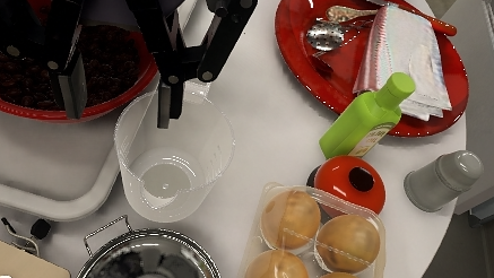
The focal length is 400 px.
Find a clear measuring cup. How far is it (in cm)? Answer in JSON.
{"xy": [161, 187], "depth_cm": 33.9}
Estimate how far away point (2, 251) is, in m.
0.258
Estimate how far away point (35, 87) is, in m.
0.338
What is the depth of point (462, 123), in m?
0.487
